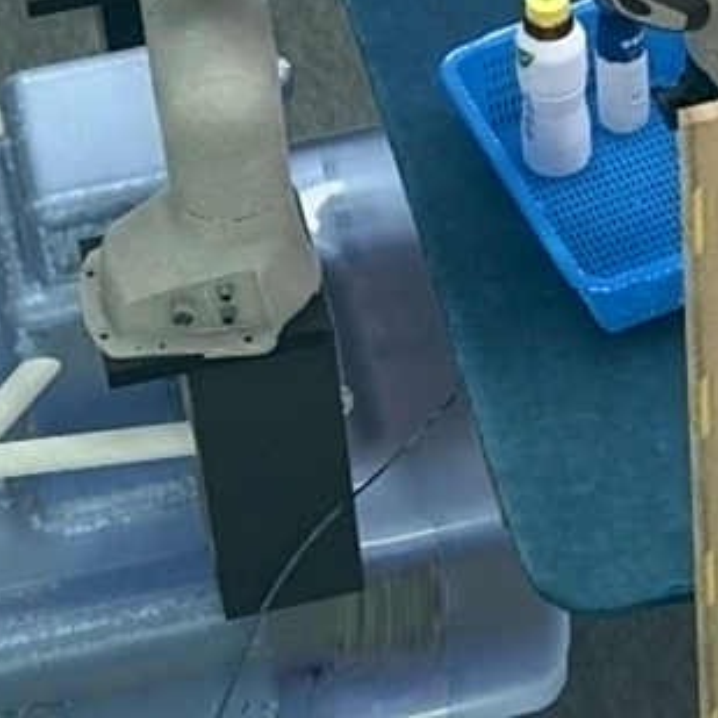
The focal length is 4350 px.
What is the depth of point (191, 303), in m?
3.955
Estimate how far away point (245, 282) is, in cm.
394.9
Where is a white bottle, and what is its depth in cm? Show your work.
Pixel: (551, 112)
Edge pixels: (523, 95), (583, 93)
Size in pixels = √((583 - 523)² + (95 - 93)²) = 60 px
Actual size ≈ 5.6 cm
Distance = focal length × actual size / size in pixels = 4350 × 5.6 / 60 = 406.0 cm
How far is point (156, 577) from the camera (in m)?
4.321
